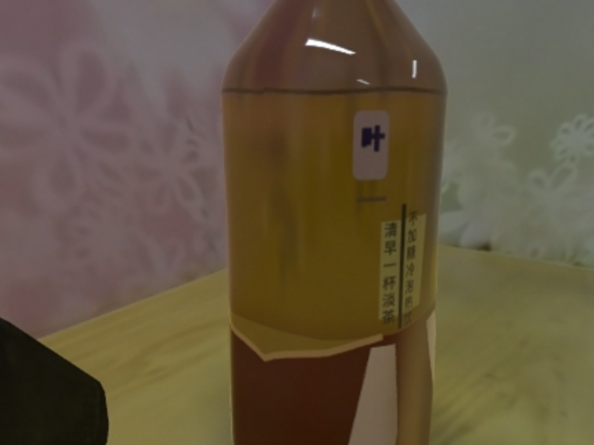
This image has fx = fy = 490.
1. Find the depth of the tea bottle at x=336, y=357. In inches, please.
about 5.1 inches
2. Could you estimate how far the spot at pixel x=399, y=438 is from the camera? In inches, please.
about 5.5 inches
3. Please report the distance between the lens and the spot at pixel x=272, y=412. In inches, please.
about 5.6 inches
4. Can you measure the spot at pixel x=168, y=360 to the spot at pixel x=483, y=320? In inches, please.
about 7.4 inches
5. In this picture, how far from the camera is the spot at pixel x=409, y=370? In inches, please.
about 5.5 inches
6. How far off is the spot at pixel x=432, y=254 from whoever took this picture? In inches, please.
about 5.5 inches
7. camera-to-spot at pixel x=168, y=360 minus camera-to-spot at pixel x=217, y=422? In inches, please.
about 2.0 inches
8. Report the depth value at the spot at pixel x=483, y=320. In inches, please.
about 11.8 inches
